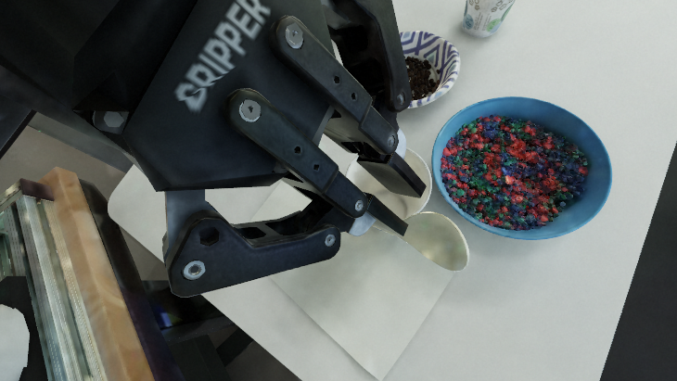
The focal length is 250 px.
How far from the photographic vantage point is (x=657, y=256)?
1.612 feet

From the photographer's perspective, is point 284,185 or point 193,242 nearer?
point 193,242

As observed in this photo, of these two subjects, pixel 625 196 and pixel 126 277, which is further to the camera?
pixel 126 277

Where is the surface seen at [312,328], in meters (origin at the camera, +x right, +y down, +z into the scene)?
(-0.036, 0.186, 0.331)

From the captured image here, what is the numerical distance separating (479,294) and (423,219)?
0.733 ft

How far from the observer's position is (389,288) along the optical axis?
12.82 inches

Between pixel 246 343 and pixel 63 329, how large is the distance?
831 millimetres

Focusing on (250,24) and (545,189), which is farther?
(545,189)

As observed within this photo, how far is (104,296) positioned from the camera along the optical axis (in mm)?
337

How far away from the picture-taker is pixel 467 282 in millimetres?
314

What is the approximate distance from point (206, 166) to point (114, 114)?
0.87 inches

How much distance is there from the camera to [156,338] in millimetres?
361

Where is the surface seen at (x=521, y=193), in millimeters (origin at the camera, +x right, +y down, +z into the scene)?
(216, 3, 299)

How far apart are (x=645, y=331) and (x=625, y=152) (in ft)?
1.24

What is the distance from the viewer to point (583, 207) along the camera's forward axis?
26.8 centimetres

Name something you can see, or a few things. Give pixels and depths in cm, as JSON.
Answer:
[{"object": "patterned bowl", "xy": [446, 64], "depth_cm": 39.2}, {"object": "blue bowl", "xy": [523, 106], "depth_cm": 31.2}]

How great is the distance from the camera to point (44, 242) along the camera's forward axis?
34.7cm

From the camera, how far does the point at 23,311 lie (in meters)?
0.29
